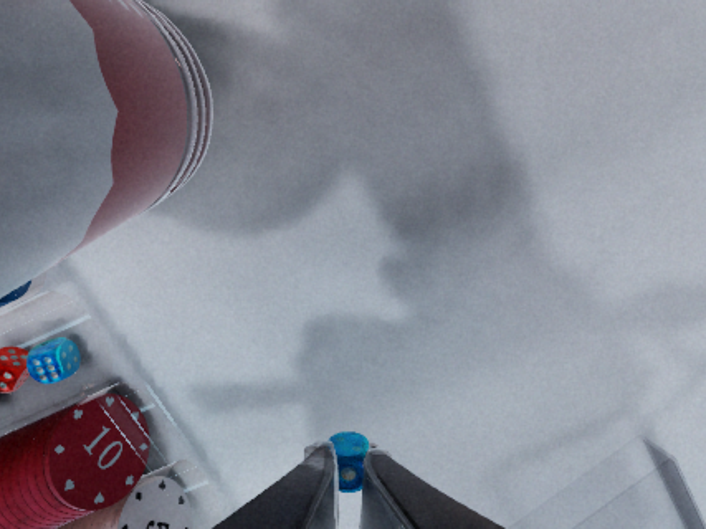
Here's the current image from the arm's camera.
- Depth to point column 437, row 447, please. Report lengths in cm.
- 20.1 cm.
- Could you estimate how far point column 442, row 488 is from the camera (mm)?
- That's 209 mm.
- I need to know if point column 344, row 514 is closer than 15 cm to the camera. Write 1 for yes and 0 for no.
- 0
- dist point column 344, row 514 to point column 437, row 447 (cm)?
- I get 5.3 cm.
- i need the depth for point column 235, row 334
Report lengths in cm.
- I'd say 17.7 cm.
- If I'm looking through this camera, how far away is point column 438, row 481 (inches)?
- Around 8.2 in.
